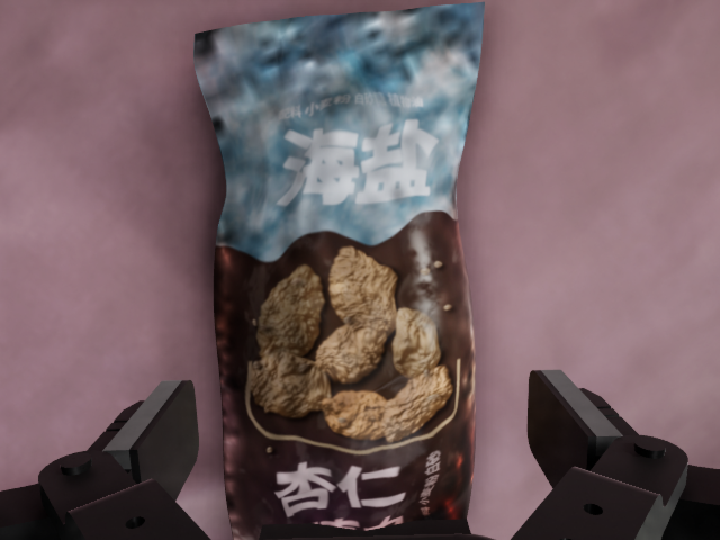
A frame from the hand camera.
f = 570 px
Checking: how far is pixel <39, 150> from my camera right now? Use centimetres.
About 19 centimeters
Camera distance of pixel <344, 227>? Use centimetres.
About 17 centimeters
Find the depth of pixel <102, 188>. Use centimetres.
About 20 centimeters
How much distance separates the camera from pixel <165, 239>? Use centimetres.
About 20 centimeters
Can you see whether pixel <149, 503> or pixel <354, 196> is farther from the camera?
Pixel <354, 196>
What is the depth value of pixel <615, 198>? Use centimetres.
About 20 centimeters
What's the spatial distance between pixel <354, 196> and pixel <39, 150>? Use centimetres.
About 11 centimeters
